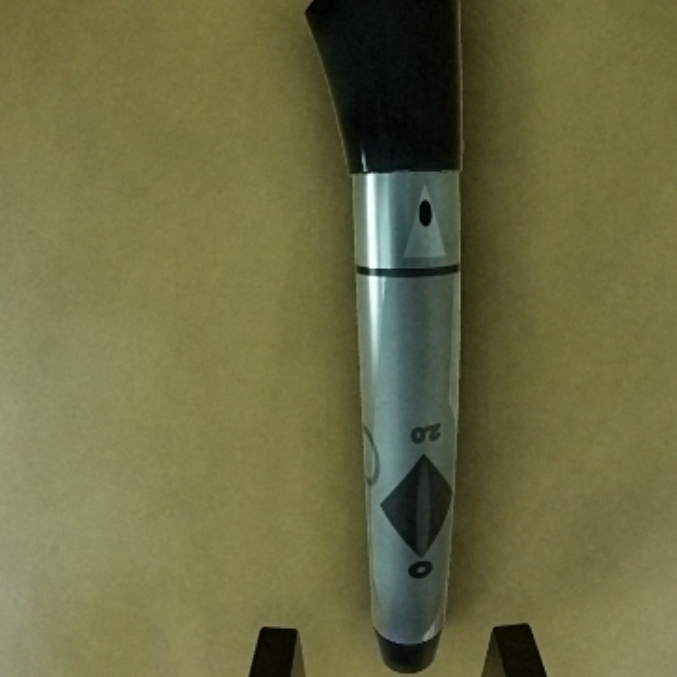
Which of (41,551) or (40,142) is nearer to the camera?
(40,142)

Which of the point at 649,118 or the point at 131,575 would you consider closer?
the point at 649,118

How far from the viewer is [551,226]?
7.5cm

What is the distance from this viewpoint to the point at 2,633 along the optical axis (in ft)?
0.386

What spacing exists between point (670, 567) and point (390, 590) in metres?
0.074

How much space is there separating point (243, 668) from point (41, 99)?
0.460 ft

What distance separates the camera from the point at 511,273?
0.253 ft

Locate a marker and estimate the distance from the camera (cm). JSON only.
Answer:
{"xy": [420, 392], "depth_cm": 6.7}

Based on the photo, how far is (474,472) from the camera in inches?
3.44

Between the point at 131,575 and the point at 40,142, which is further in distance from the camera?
the point at 131,575

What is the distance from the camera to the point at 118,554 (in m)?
0.100

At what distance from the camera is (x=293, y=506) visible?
0.092 metres

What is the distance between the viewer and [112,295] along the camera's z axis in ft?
0.273

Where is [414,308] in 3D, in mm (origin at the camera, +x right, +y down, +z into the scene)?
(10, -4, 64)

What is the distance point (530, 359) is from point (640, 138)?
0.044 m

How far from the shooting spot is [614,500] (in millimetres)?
87

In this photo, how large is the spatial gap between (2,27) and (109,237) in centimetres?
5.5

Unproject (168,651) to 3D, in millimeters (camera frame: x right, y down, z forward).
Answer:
(-48, 84, 109)
